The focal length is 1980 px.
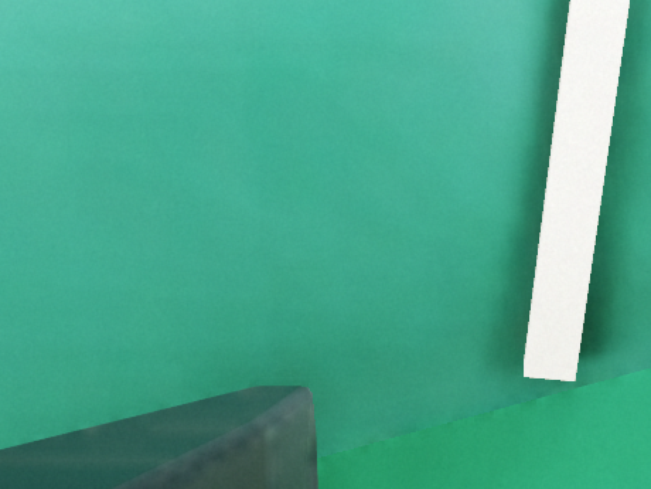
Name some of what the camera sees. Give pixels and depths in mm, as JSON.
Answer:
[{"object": "loose stick", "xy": [548, 330], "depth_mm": 106}]

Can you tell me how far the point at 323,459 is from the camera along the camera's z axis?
0.421 feet

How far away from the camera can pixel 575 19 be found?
0.318ft

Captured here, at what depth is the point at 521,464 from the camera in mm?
127

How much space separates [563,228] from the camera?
10.3 cm

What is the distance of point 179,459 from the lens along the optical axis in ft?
0.176

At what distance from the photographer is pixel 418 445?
0.127m

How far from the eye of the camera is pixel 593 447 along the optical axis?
0.414 ft
